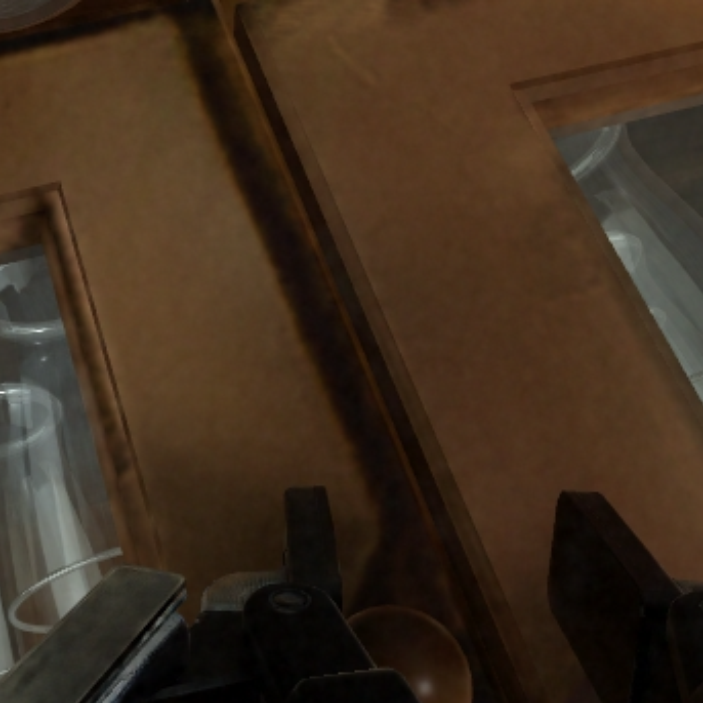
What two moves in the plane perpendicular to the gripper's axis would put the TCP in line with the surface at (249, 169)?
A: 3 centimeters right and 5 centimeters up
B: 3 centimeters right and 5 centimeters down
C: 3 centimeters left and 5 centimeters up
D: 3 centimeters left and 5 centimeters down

C

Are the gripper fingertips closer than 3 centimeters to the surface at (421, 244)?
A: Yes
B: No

B

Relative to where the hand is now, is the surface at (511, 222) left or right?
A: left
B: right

B

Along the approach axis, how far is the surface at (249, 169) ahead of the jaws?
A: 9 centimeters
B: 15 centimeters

A

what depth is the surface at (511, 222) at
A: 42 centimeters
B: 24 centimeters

B

